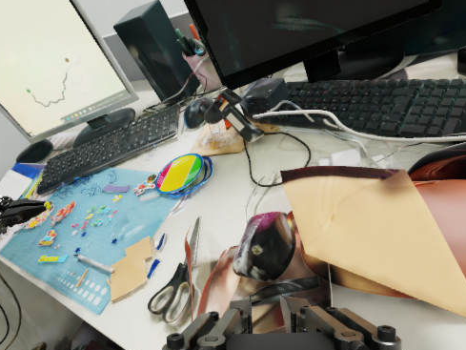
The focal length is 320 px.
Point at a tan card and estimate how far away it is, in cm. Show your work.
Position in the image: (350, 204)
Opposite edges: (372, 280), (412, 181)
Size in pixels = sqrt((412 - 372)**2 + (280 - 181)**2) = 107 px
Physical size ~ 10.6 cm
Distance = focal length * physical size / size in pixels = 320 * 10.6 / 107 = 31.7 cm
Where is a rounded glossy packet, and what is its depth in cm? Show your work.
Position in the image: (254, 256)
Opposite edges: (255, 279), (282, 210)
Size in pixels = sqrt((282 - 255)**2 + (279 - 210)**2) = 74 px
Physical size ~ 8.9 cm
Distance = focal length * physical size / size in pixels = 320 * 8.9 / 74 = 38.5 cm
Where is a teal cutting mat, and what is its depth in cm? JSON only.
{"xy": [130, 224], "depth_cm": 61.6}
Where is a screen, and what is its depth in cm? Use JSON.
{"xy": [15, 50], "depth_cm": 73.1}
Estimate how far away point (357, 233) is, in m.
0.325
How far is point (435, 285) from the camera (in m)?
0.274
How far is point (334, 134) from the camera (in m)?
0.529
